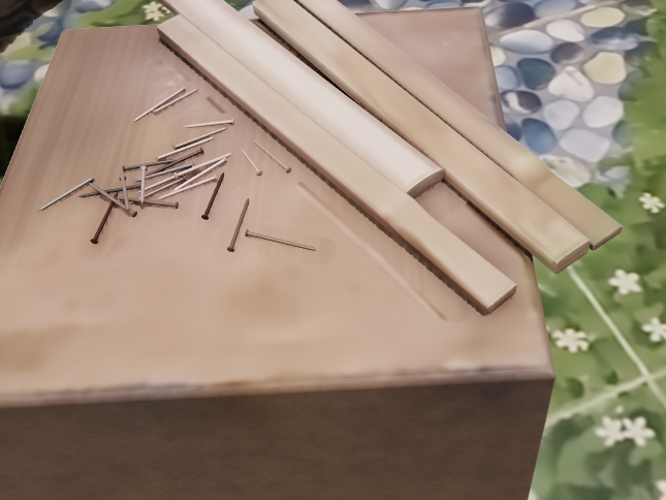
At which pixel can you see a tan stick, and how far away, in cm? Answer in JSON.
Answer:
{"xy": [490, 283], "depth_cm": 29.7}

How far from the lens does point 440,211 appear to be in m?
0.33

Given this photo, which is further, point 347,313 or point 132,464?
point 132,464

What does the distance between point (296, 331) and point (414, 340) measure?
0.148 ft

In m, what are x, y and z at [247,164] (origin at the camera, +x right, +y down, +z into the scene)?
(-0.039, -0.039, 0.359)

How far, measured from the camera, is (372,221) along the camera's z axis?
1.084 feet

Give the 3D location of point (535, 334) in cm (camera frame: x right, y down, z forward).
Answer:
(7.6, 3.2, 28.8)

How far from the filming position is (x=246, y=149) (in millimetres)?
365

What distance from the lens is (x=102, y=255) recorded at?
332mm

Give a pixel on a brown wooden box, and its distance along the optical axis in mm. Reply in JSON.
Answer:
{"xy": [200, 407], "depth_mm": 294}

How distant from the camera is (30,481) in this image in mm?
340

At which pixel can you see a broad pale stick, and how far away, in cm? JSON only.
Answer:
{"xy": [400, 160], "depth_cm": 33.8}

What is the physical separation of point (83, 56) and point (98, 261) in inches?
5.70

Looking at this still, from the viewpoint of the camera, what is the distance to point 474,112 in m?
0.36

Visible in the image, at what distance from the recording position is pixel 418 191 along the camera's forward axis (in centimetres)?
33.4

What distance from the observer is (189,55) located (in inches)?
15.80

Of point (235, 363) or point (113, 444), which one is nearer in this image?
point (235, 363)

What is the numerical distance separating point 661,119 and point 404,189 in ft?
1.58

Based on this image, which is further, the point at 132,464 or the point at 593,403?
the point at 593,403
